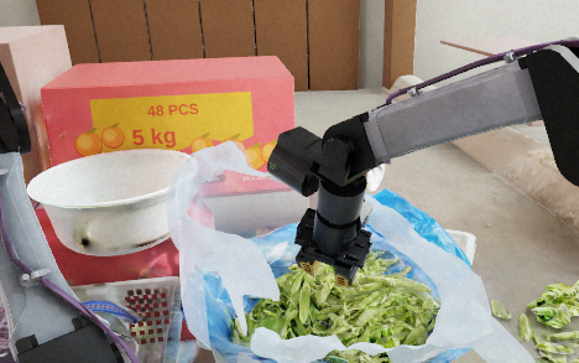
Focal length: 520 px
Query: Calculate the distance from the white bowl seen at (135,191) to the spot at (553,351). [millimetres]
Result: roughly 837 millimeters
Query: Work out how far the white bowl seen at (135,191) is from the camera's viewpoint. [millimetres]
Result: roughly 1021 millimeters
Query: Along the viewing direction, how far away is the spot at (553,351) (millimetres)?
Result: roughly 899 millimeters
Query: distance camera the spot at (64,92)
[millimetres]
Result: roughly 995 millimeters
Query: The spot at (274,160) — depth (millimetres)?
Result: roughly 649 millimeters
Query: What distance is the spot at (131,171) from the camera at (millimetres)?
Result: roughly 1011 millimeters
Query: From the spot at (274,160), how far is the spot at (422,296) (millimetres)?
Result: roughly 325 millimeters
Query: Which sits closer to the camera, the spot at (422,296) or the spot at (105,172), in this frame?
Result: the spot at (422,296)
